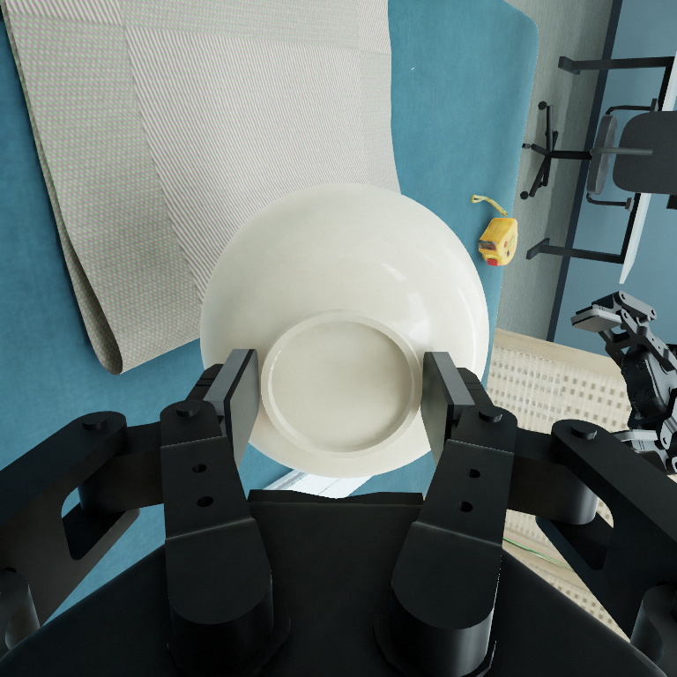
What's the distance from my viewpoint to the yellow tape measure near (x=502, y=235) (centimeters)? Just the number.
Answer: 73.5
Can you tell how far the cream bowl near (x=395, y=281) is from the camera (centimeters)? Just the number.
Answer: 15.1
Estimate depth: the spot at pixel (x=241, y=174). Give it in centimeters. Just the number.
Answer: 30.8
